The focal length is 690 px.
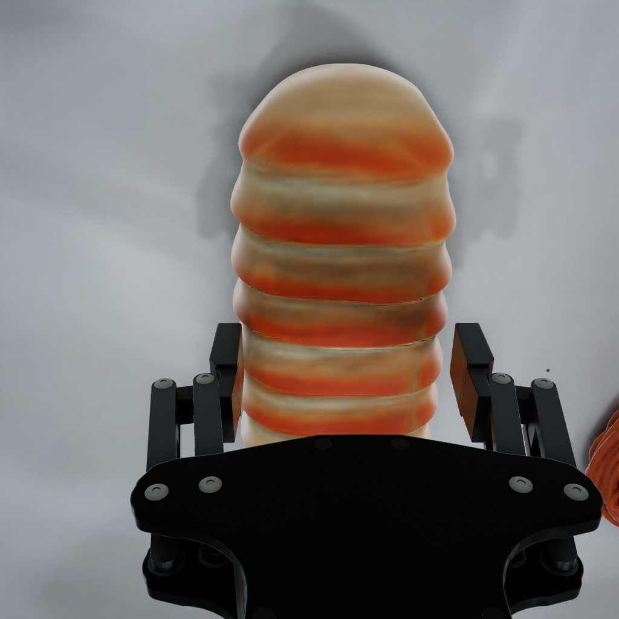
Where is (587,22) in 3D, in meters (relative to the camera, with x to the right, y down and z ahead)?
(0.077, -0.079, 0.190)

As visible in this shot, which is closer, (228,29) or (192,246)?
(228,29)

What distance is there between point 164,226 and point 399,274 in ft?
0.267

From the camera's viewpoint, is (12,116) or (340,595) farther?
(12,116)

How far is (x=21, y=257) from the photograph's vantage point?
0.737 ft

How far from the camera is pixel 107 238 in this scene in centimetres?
22.1

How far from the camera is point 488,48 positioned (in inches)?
7.62

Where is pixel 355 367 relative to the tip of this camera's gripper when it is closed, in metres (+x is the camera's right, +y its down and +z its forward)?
(0.002, 0.004, 0.001)

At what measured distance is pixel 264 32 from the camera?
0.627 ft

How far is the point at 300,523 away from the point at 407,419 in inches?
3.48

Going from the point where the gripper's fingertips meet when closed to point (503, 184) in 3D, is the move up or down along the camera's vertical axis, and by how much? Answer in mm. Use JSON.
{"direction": "up", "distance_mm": 51}

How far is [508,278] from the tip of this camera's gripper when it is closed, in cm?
7.0

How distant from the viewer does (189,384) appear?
250 mm

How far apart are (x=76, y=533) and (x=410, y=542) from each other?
0.209 m

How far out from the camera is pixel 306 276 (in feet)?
0.591

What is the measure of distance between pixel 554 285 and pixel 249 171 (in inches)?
4.51

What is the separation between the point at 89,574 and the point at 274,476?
0.205m

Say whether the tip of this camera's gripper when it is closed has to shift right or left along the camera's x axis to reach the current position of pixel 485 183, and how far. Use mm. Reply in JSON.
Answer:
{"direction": "right", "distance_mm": 44}

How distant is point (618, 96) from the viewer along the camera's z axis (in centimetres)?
20.0

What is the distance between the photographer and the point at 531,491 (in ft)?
0.431

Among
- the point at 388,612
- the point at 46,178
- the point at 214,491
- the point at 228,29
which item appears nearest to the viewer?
the point at 388,612

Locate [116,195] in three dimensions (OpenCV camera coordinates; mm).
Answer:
(-60, -35, 214)

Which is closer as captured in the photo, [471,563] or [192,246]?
[471,563]

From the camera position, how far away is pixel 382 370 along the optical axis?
0.643 feet

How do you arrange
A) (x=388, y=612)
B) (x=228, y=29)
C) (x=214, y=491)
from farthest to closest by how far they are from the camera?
(x=228, y=29)
(x=214, y=491)
(x=388, y=612)

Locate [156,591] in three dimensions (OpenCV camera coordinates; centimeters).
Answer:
(-3.0, 5.5, 13.5)

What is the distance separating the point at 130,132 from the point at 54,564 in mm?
196
